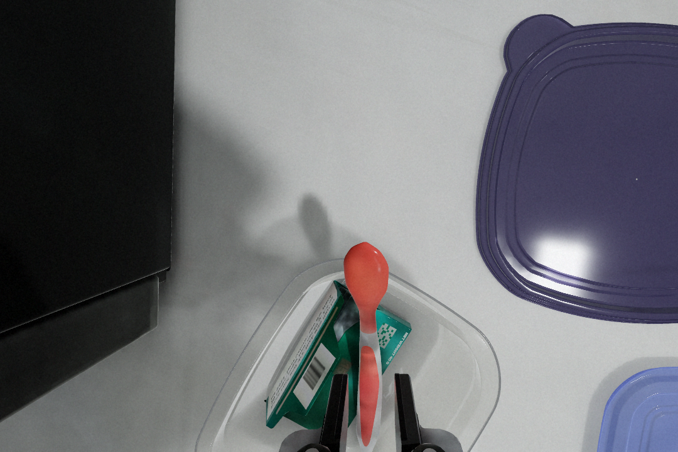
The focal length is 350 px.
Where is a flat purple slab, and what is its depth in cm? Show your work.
Location: (584, 246)
Edges: (618, 321), (643, 22)
Size in the image = √((643 - 618)² + (321 - 22)²) = 300 px
Real size ≈ 16.9 cm
Depth = focal length · real size / size in the image = 350 · 16.9 / 300 = 19.7 cm
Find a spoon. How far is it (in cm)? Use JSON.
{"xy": [371, 270], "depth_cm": 15.2}
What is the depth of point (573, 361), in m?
0.226
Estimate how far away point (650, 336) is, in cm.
22.1
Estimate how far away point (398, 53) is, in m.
0.214
